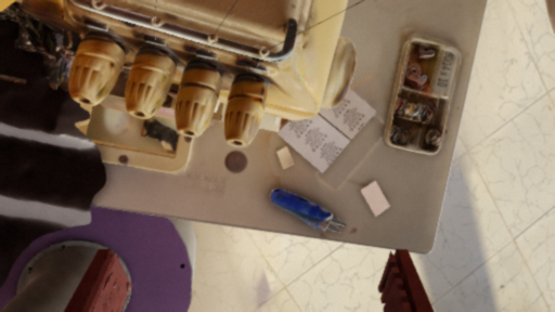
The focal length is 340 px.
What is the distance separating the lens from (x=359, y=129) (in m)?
0.423

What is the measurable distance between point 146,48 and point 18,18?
0.080 meters

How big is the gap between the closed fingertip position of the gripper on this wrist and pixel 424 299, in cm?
5.6

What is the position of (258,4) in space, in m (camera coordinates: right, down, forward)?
(-0.011, -0.086, 0.192)

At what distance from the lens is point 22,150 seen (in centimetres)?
34.4

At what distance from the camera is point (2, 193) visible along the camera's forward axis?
1.141ft

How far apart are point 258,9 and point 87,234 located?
83.3cm

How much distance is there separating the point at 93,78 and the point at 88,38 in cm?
2.6

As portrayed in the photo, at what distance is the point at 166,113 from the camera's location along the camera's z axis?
0.334m

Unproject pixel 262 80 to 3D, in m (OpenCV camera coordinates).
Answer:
(-0.010, -0.050, 0.222)

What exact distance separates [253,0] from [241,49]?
43mm

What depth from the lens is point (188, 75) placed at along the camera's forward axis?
20.8cm

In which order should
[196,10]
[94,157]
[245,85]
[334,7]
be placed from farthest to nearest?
[94,157] > [334,7] > [245,85] > [196,10]

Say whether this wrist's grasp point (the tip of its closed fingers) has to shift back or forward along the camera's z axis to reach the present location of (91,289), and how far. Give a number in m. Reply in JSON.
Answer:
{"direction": "back", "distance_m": 0.017}

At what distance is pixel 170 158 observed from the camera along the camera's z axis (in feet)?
1.251

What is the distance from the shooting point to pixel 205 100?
20.5cm

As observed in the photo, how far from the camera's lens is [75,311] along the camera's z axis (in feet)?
0.323

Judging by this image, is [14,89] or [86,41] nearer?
[86,41]

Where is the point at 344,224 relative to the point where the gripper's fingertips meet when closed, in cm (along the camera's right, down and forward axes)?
(9.3, 4.6, 30.4)

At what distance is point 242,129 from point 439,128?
331 millimetres

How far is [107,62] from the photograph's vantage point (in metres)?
0.195

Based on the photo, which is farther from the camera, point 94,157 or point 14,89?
point 94,157

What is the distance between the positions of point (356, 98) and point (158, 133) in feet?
0.827

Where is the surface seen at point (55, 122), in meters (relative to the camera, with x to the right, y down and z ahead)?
(-0.171, -0.026, 0.260)

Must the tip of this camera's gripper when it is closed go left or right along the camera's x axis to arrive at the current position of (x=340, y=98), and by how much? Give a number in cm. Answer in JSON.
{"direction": "right", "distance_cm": 6.4}

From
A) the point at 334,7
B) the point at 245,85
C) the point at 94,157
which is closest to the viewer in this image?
the point at 245,85
